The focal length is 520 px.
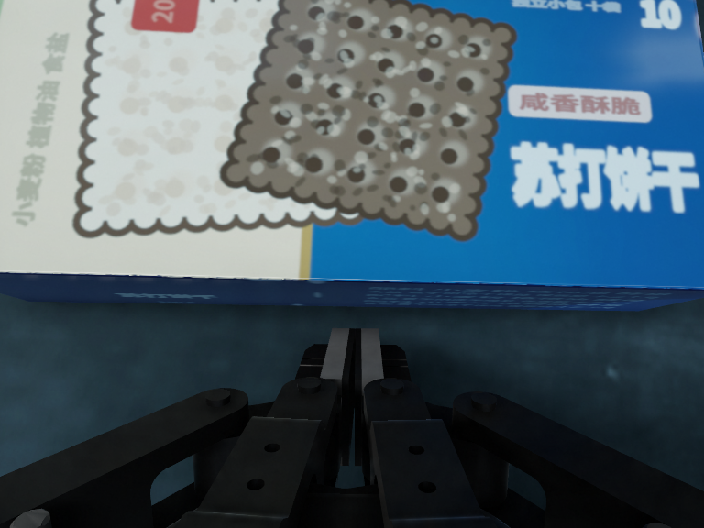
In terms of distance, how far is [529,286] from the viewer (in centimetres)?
14.0

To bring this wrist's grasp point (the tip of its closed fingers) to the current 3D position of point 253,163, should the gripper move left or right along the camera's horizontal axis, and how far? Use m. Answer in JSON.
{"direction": "left", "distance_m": 0.028}

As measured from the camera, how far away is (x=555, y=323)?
18.9 centimetres

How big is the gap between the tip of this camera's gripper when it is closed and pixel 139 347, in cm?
7.8

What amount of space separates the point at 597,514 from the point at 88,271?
12.2 cm

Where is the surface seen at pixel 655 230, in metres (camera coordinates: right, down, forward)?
(0.084, -0.009, 0.145)

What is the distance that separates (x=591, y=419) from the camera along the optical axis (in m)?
0.182

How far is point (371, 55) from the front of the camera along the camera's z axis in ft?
0.499

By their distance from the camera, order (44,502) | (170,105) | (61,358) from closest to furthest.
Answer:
(44,502) < (170,105) < (61,358)

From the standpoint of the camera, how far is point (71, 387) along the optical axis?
0.571 feet

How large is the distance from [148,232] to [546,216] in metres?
0.106

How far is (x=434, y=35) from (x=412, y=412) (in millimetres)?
111

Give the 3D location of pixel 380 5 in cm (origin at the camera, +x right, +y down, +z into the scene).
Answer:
(0.9, -7.7, 15.6)

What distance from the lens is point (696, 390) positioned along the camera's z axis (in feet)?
0.613

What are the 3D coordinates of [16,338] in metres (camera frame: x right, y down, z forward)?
(-0.113, 0.025, 0.176)

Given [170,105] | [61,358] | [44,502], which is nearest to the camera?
[44,502]

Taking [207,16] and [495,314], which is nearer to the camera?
[207,16]

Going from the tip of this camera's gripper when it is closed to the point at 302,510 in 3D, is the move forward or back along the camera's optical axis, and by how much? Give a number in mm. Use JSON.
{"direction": "back", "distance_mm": 74}

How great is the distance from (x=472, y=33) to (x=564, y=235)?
0.066m

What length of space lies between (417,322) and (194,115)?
0.100 metres

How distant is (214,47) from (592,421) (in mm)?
172

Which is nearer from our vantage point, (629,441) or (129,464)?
(129,464)

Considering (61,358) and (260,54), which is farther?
(61,358)

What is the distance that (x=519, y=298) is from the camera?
16.1 centimetres

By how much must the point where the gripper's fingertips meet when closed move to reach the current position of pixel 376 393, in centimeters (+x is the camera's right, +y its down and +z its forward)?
(0.4, -0.3, -4.1)

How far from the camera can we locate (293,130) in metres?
0.145

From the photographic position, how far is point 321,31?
15.3 cm
